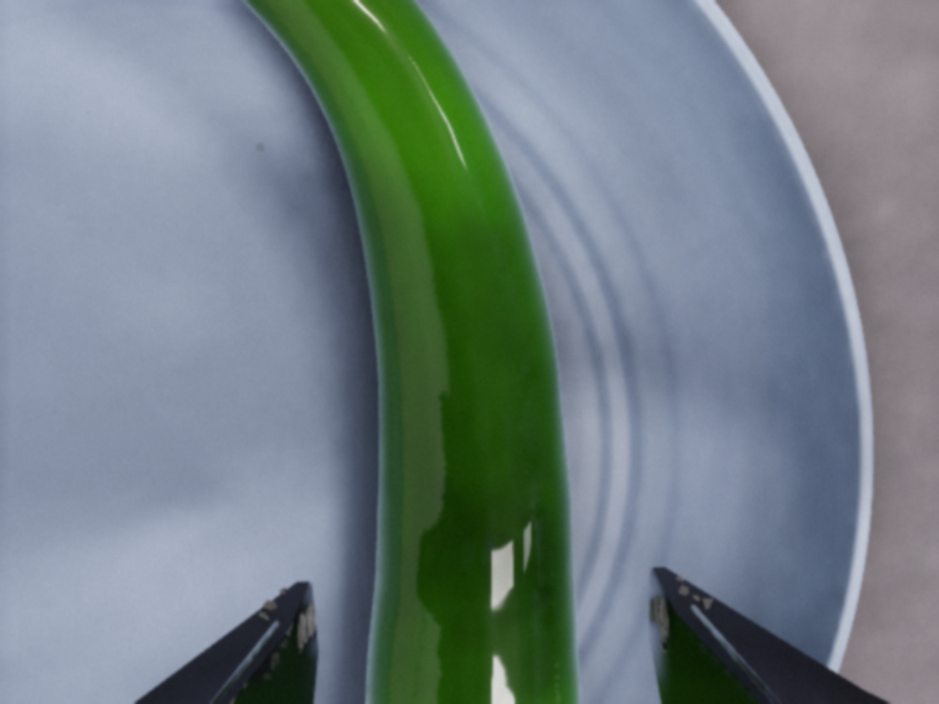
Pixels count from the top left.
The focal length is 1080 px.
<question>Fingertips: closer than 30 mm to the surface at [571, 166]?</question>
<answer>No</answer>
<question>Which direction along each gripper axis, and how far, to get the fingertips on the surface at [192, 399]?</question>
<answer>Left 43 mm, up 17 mm and forward 35 mm</answer>
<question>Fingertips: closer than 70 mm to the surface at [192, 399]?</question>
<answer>Yes</answer>
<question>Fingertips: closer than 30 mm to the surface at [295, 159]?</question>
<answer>No</answer>
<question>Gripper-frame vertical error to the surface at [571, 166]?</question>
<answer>Up 51 mm</answer>
